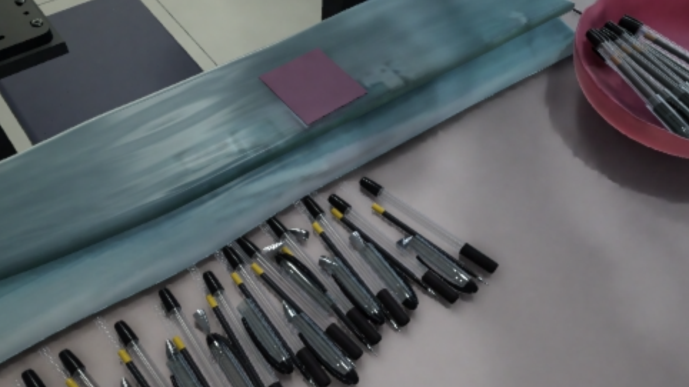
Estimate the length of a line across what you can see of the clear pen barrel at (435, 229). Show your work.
Actual span ≈ 12.5 cm
Endpoints: (360, 179), (495, 269)
Span in the image = √((495 - 360)² + (269 - 179)²) = 162 px
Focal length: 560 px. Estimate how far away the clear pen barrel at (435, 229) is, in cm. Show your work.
Distance = focal length × actual span / span in the image = 560 × 12.5 / 162 = 43.2 cm
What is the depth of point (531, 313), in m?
0.398
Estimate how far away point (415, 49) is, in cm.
47.3
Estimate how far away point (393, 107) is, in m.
0.456
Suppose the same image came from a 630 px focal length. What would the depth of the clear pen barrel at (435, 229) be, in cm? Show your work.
Distance = focal length × actual span / span in the image = 630 × 12.5 / 162 = 48.6 cm
